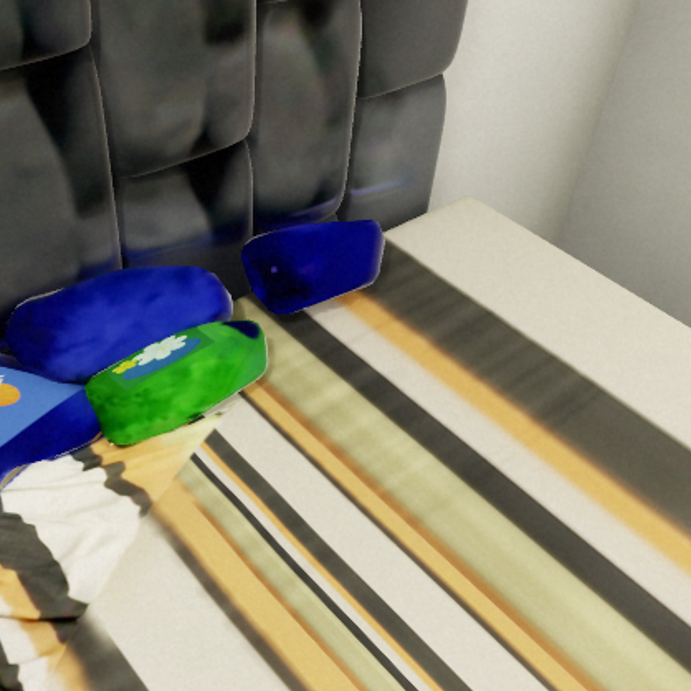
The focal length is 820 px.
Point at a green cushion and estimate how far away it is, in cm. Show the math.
Location: (134, 394)
Opposite edges: (97, 419), (264, 336)
Apparent size = sqrt((264 - 97)^2 + (419 - 336)^2) = 186 px
Real size: about 33.9 cm
Distance = focal length * real size / apparent size = 820 * 33.9 / 186 = 149.5 cm
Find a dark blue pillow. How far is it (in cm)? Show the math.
Location: (352, 248)
Opposite edges: (305, 224), (328, 300)
Apparent size = sqrt((328 - 305)^2 + (300 - 224)^2) = 79 px
Real size: about 16.7 cm
Distance = focal length * real size / apparent size = 820 * 16.7 / 79 = 173.3 cm
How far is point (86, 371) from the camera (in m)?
1.413
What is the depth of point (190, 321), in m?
1.484
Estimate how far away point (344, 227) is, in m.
1.688
